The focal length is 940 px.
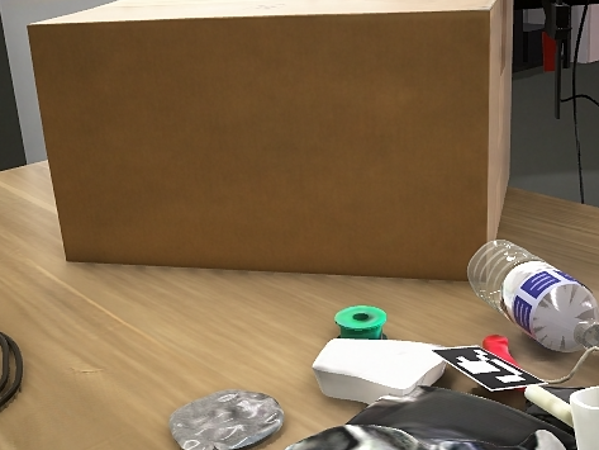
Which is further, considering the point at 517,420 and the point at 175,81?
the point at 175,81

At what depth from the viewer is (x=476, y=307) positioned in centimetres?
86.2

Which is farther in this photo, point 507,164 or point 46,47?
point 507,164

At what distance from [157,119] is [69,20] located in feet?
0.45

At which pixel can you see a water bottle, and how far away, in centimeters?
[507,280], 78.4 centimeters

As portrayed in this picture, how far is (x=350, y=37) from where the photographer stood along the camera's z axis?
86.9cm

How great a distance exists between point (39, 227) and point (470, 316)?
584 millimetres

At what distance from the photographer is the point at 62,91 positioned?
97.3 cm

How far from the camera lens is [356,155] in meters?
0.91

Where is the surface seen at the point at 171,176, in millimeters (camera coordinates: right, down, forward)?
(-133, -50, 972)

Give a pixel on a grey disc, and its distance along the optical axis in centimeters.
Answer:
[243,411], 70.4 centimeters

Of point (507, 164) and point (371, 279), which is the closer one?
point (371, 279)

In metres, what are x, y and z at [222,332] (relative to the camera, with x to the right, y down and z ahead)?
(-0.070, 0.098, 0.849)

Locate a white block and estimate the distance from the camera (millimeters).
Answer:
(395, 361), 726 millimeters

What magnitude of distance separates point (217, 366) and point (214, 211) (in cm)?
22.9

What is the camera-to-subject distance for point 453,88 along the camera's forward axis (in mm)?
858

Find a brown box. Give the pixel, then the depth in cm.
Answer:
[318, 184], 92.8 cm

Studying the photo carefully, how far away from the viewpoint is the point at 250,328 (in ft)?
2.80

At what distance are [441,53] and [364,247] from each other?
20.7cm

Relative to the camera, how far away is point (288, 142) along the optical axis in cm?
92.2

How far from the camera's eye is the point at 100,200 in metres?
1.01
